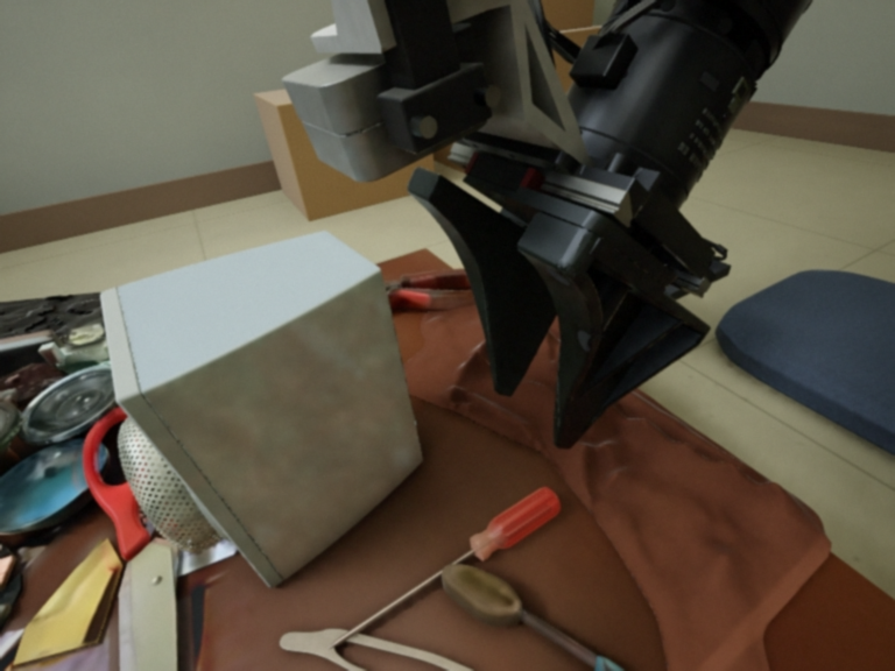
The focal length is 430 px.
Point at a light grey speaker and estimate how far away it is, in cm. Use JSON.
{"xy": [266, 376], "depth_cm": 18.3}
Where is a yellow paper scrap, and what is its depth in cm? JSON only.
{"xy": [85, 619], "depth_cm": 23.5}
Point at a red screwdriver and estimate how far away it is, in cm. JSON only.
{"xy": [523, 511], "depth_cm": 25.1}
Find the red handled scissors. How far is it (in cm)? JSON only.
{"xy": [152, 580], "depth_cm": 24.5}
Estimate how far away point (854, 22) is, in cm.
132.1
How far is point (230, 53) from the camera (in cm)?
126.4
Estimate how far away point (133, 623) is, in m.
0.23
